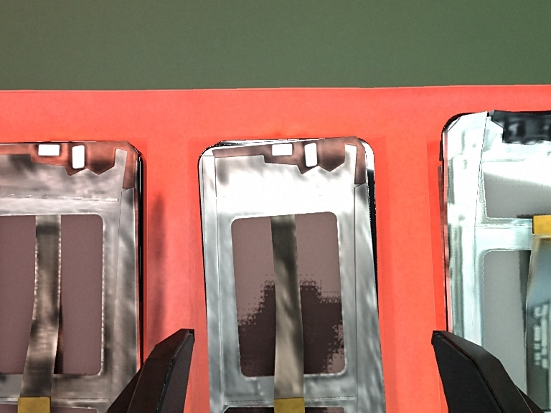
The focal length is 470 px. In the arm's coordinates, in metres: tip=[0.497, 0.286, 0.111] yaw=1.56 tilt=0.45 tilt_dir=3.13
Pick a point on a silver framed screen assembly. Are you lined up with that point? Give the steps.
Silver framed screen assembly: at (290, 322)
Going straight down, the gripper lands at: (302, 311)
Gap right in the picture ≈ -0.006 m
Gap up in the picture ≈ -0.005 m
Picture right, in the arm's axes = (cos(yaw), sin(yaw)) = (cos(1.56), sin(1.56)) = (0.011, 1.000)
Picture up, in the arm's axes = (-sin(yaw), cos(yaw)) = (-1.000, 0.011)
Move = gap right × picture right + gap up × picture up = -0.006 × (0.011, 1.000) + (-0.005) × (-1.000, 0.011) = (0.005, -0.006) m
Goal = tip + move = (0.497, 0.286) + (0.005, -0.006) = (0.502, 0.280) m
Distance to move = √(0.005² + (-0.006)²) = 0.008 m
Lined up (within 0.02 m)? 0.008 < 0.02, so yes
